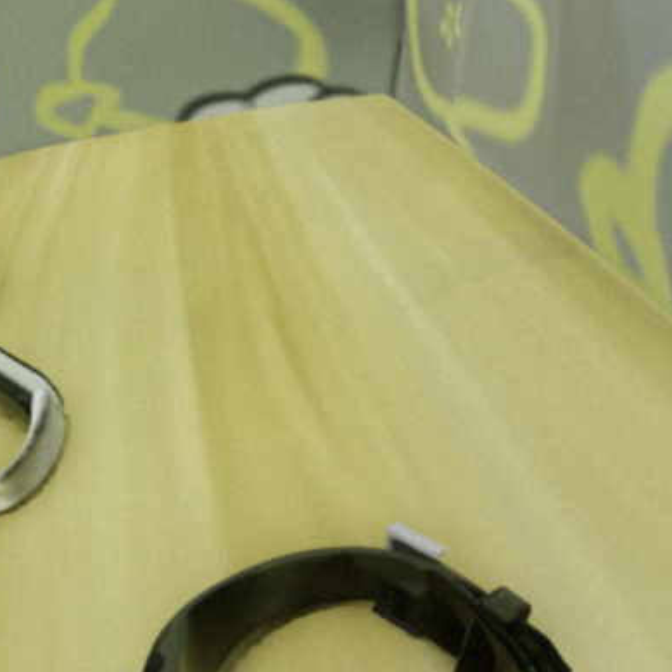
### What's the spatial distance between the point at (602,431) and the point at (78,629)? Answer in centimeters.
Around 16.0 centimeters, point to point.

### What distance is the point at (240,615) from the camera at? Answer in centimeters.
13.3 centimeters from the camera.

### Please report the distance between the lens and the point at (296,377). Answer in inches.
Estimated at 8.8 inches.

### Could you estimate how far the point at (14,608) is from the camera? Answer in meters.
It's about 0.149 meters away.

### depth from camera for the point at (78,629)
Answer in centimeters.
14.5 centimeters from the camera.

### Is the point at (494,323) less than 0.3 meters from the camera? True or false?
True

